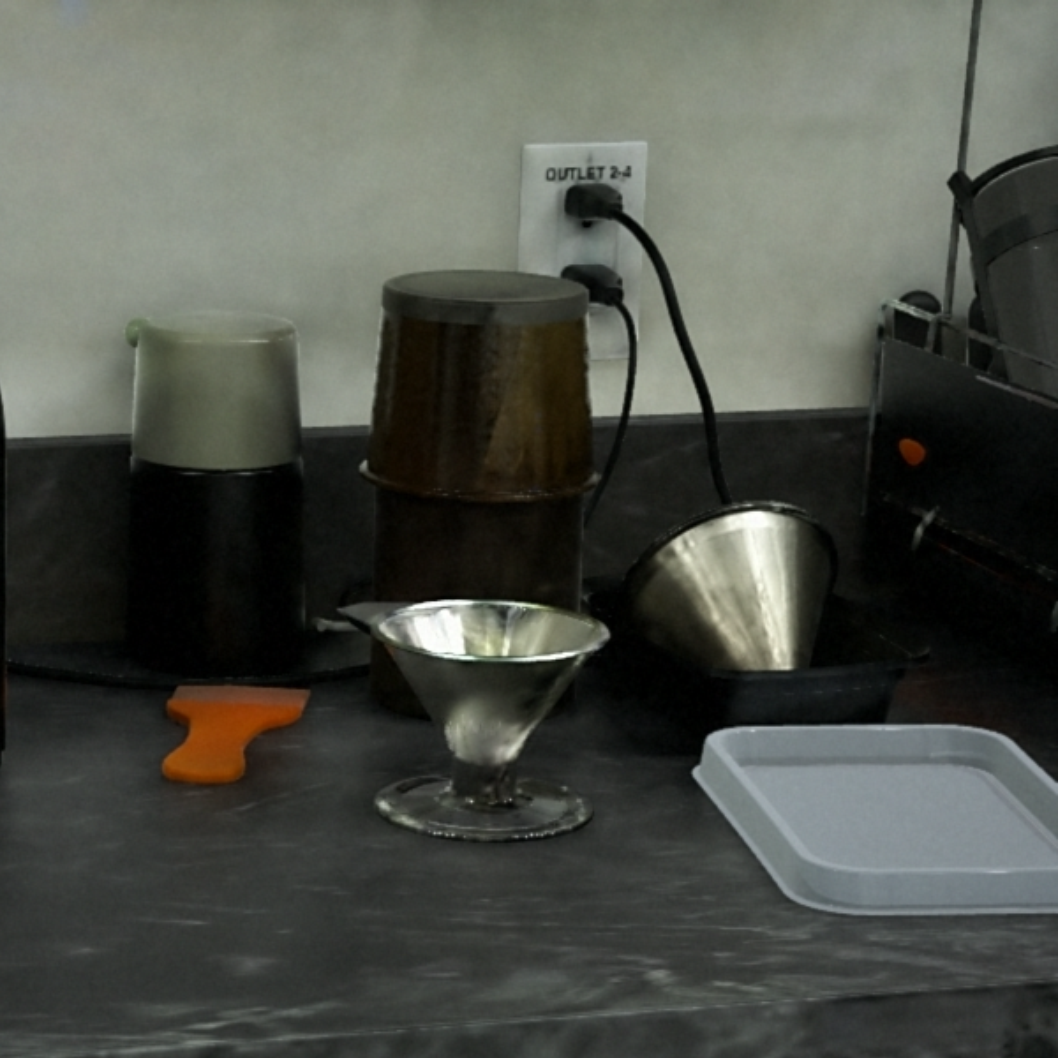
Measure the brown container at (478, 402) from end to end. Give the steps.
Actual span ≈ 10.3 cm
Edges: (373, 386), (590, 386)
Apparent span = 590 - 373 = 217 px
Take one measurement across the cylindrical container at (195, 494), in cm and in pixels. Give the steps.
Actual span ≈ 8.7 cm
Edges: (130, 495), (302, 494)
Apparent span = sqrt((302 - 130)^2 + (495 - 494)^2) = 172 px
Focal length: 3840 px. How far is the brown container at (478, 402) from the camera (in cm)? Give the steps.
Depth = focal length * actual span / apparent span = 3840 * 10.3 / 217 = 182.3 cm
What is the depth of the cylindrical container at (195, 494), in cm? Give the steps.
Depth = focal length * actual span / apparent span = 3840 * 8.7 / 172 = 194.2 cm
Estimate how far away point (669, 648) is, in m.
1.870
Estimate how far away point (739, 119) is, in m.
2.047
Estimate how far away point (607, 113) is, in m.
2.027
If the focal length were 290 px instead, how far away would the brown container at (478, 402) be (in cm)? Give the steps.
Depth = focal length * actual span / apparent span = 290 * 10.3 / 217 = 13.8 cm
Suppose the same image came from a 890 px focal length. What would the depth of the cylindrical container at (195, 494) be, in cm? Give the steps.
Depth = focal length * actual span / apparent span = 890 * 8.7 / 172 = 45.0 cm
